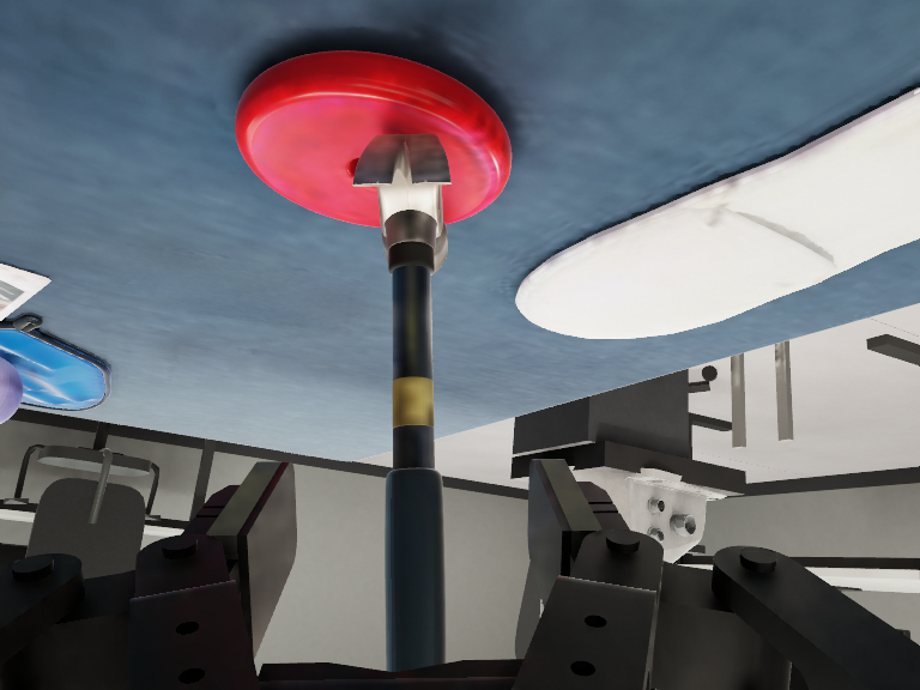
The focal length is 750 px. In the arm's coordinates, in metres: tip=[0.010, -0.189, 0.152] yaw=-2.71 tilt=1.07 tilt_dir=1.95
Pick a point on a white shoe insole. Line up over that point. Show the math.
White shoe insole: at (682, 250)
Going straight down, the gripper lands: above the picture
Gap right in the picture ≈ 0.094 m
Gap up in the picture ≈ -0.120 m
Picture right, in the arm's axes = (cos(yaw), sin(yaw)) = (cos(-2.71), sin(-2.71)) = (-0.908, -0.418)
Picture up, in the arm's axes = (-sin(yaw), cos(yaw)) = (0.418, -0.908)
Move = gap right × picture right + gap up × picture up = 0.094 × (-0.908, -0.418) + (-0.120) × (0.418, -0.908) = (-0.136, 0.070) m
Goal = tip + move = (0.010, -0.189) + (-0.136, 0.070) = (-0.126, -0.119) m
Length of the move = √((-0.136)² + 0.070²) = 0.153 m
Already lined up (within 0.02 m)? 0.153 ≥ 0.02, so no
